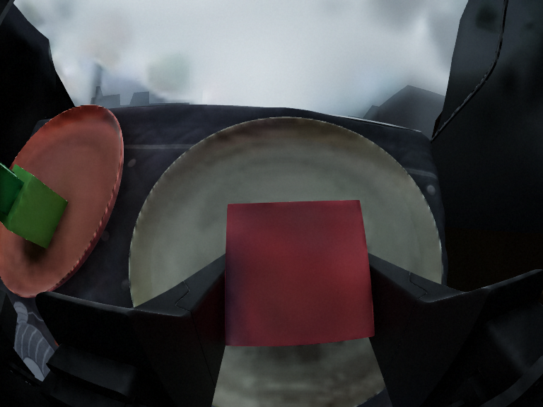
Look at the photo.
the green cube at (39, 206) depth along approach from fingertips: 1.7 inches
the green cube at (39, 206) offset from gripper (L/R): 8.0 inches left
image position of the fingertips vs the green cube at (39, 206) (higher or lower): lower
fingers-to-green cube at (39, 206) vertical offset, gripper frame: 0.4 inches up
